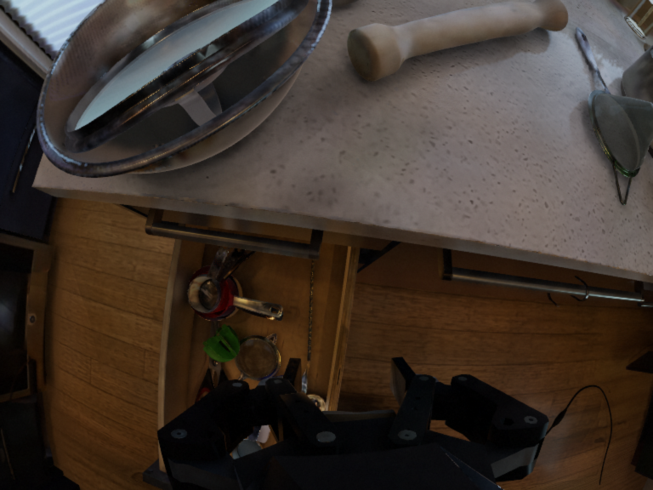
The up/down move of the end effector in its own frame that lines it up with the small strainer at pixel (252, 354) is 8.2 cm down.
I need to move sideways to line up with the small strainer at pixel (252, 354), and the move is 12.9 cm left.
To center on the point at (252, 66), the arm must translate left.
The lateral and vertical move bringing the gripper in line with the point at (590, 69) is 30.3 cm right and 29.1 cm up.
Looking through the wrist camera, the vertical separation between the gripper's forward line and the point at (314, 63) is 22.1 cm up.
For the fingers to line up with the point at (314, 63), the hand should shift 2.2 cm left.
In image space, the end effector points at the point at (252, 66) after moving up.
